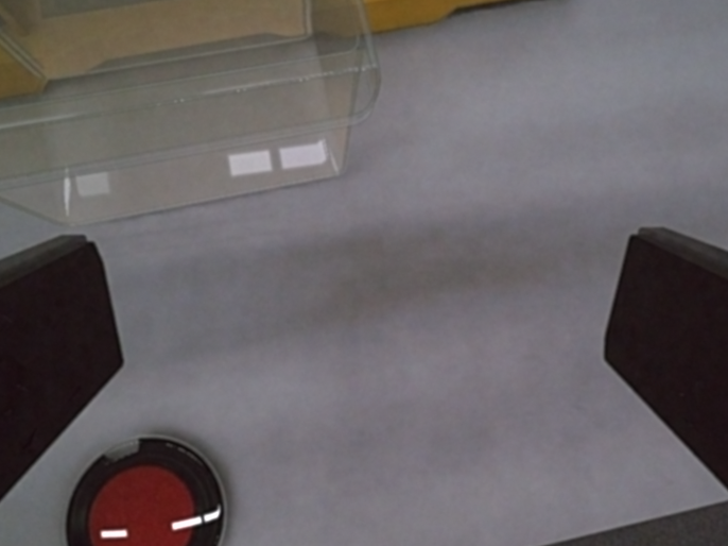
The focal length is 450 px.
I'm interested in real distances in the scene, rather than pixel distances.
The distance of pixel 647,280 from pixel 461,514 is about 0.154 metres.
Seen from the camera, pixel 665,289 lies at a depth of 0.065 metres.
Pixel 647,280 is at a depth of 0.069 metres.
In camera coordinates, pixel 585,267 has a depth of 0.209 metres.
